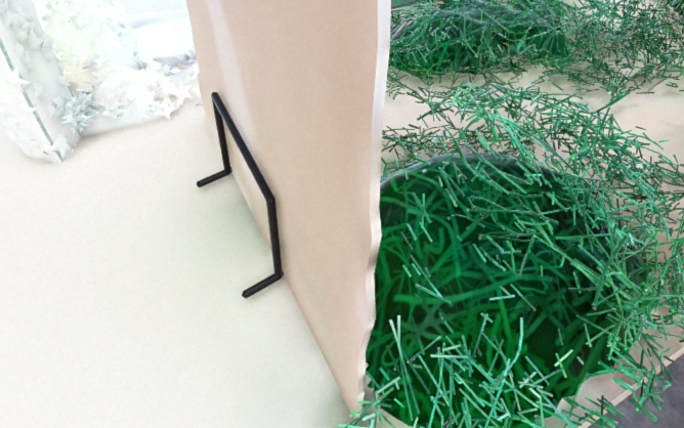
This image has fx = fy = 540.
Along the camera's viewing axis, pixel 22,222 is 50cm out.
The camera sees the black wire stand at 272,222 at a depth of 41cm.
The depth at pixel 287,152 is 33cm.
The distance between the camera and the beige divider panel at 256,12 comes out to 30cm.
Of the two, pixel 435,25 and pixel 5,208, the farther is pixel 435,25.
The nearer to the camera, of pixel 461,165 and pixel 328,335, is pixel 328,335.
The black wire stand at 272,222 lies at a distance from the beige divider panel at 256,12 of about 16cm.
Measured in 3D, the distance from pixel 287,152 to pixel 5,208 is 34cm.
